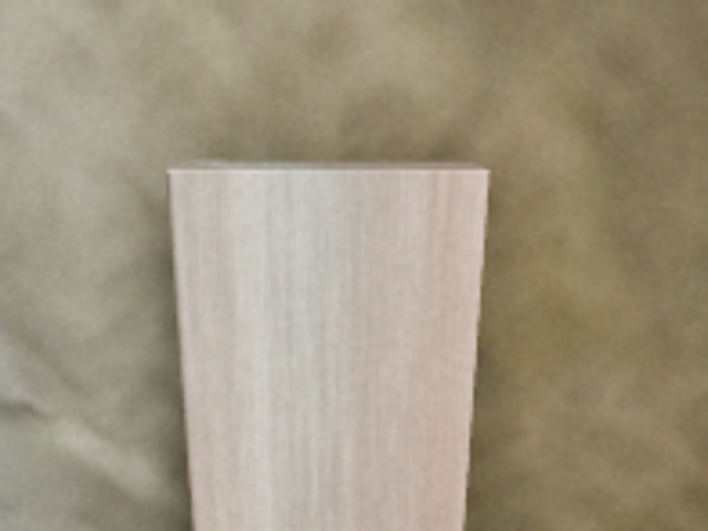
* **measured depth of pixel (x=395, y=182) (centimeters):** 8
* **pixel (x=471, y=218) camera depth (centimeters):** 9
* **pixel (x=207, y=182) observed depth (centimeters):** 8
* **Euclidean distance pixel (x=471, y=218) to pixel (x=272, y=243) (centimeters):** 3
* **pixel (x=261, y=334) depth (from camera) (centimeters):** 9
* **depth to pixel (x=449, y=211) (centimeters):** 8
